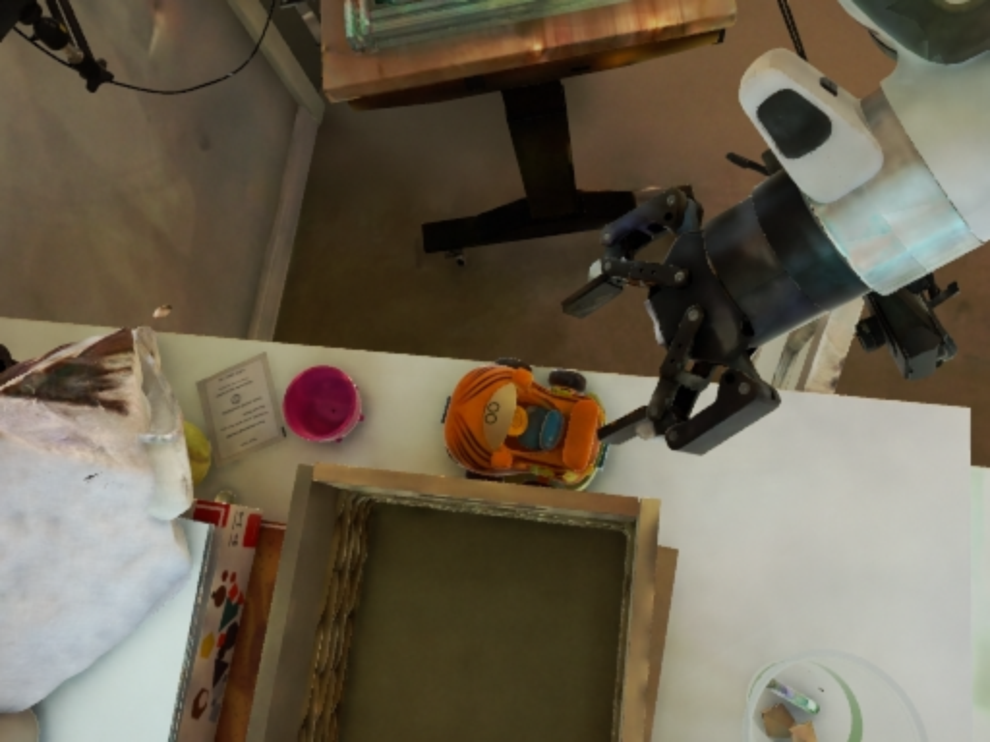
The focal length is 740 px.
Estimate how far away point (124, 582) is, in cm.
43.7
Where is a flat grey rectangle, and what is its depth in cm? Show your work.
Pixel: (227, 408)
Opposite edges: (230, 367), (252, 453)
Size in pixels = √((252 − 230)² + (453 − 367)²) = 89 px
Physical size ≈ 7.7 cm
Depth = focal length × physical size / size in pixels = 740 × 7.7 / 89 = 64.0 cm
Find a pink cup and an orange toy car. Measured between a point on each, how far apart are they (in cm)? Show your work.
Pink cup: at (327, 395), depth ≈ 60.2 cm
Orange toy car: at (561, 422), depth ≈ 51.6 cm
Difference across the image ≈ 18.3 cm
Depth difference = 60.2 − 51.6 = 8.6 cm
Straight-line distance = √(difference across the image² + depth difference²) = √(18.3² + 8.6²) = 20.2 cm
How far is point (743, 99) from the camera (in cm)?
33.3
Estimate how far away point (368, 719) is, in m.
0.47
